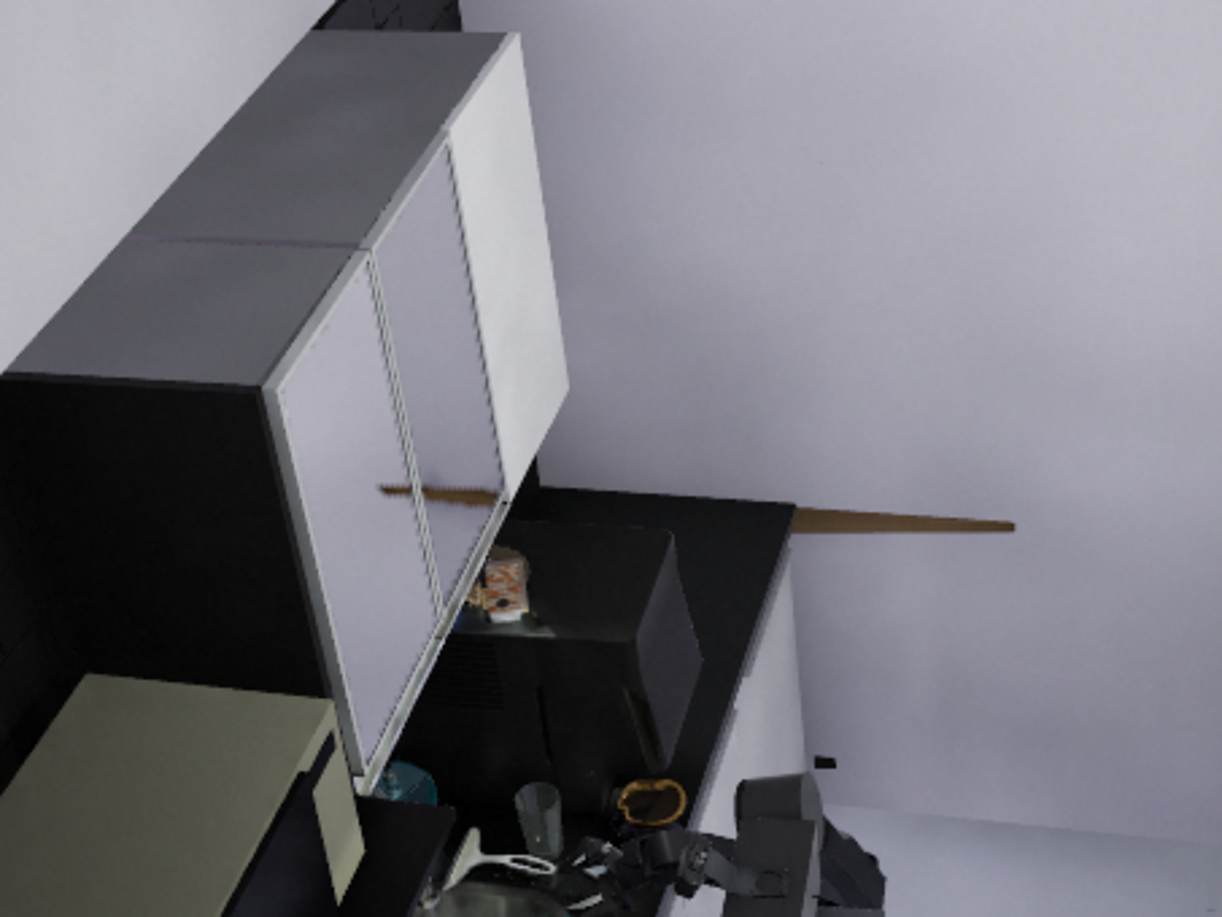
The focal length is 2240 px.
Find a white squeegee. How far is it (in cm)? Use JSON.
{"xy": [470, 856], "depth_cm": 388.5}
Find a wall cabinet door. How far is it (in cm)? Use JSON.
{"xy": [368, 470], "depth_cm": 297.9}
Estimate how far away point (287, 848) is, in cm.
264.0
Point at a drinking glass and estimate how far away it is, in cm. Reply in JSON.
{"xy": [535, 826], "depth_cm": 381.6}
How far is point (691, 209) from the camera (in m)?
4.348
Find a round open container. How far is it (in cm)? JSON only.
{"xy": [662, 799], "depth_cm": 384.6}
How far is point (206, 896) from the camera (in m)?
2.511
